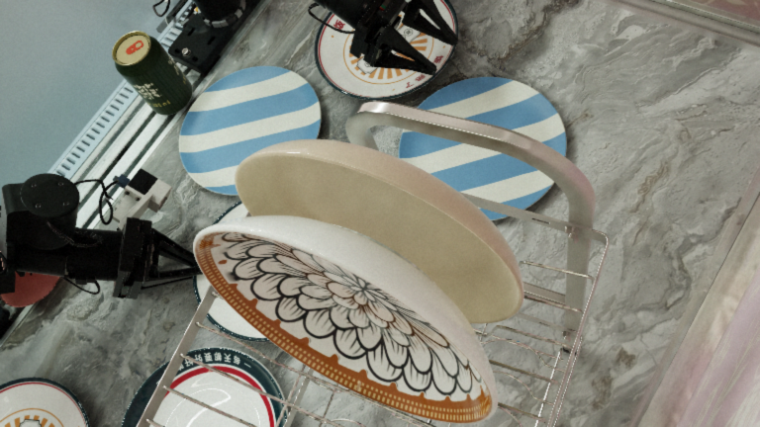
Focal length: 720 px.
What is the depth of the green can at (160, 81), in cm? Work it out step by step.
True span ≈ 12.4 cm
Opposite edges: (120, 37), (184, 107)
Span in the image = √((184 - 120)² + (107 - 37)²) = 95 px
Depth = focal length · true span / span in the image = 720 · 12.4 / 95 = 94.0 cm
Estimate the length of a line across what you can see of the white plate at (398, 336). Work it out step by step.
True span ≈ 17.6 cm
Opposite edges: (210, 226), (497, 393)
Span in the image = √((497 - 210)² + (393 - 226)²) = 332 px
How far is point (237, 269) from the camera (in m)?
0.47
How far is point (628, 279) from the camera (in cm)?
77.4
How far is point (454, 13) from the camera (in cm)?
94.7
